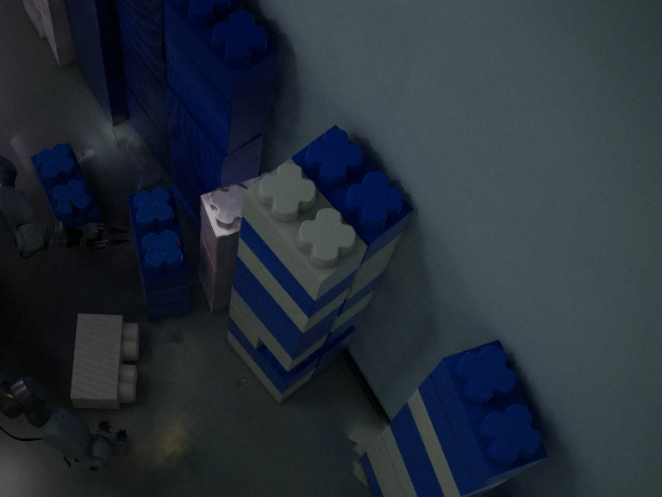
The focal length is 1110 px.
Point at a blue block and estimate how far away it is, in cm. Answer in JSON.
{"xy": [171, 258], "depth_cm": 353.9}
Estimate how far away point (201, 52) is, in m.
2.903
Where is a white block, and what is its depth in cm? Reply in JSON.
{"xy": [110, 344], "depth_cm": 379.4}
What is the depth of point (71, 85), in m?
4.281
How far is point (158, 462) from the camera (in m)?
3.822
